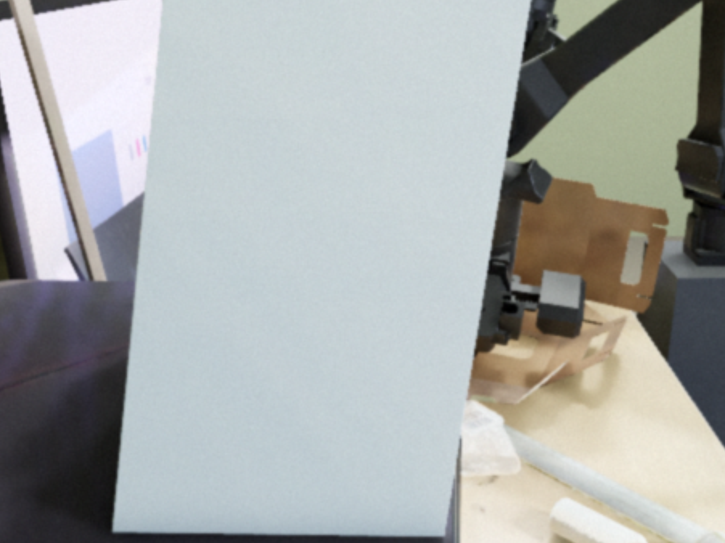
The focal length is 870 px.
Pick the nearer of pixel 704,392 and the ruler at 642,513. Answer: ruler at 642,513
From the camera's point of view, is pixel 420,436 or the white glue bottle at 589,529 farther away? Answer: white glue bottle at 589,529
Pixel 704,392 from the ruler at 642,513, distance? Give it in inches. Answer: 21.3
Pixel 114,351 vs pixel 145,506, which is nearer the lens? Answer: pixel 145,506
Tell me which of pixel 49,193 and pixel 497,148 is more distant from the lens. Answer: pixel 49,193
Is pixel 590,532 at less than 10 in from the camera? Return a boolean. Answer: False
